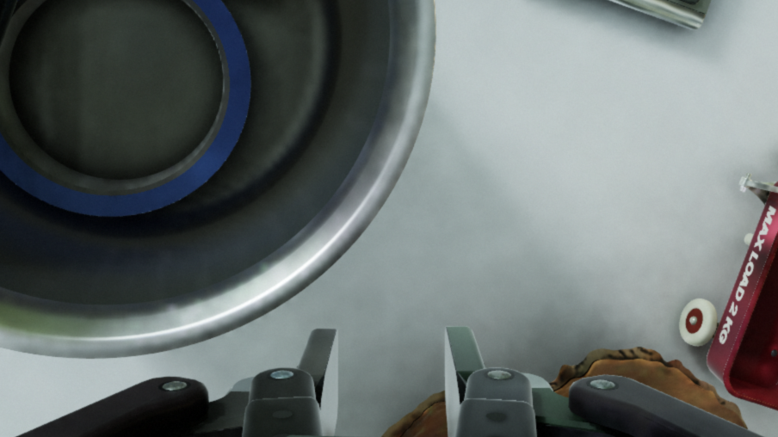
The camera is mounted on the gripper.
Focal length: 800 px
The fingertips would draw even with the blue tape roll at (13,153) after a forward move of 7.6 cm.
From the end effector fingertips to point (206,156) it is 12.2 cm.
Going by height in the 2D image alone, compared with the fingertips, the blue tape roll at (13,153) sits higher.
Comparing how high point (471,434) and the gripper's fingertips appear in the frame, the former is lower.
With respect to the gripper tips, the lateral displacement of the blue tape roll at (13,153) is 12.8 cm left.
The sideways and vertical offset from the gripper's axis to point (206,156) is 6.6 cm left and 4.7 cm up.
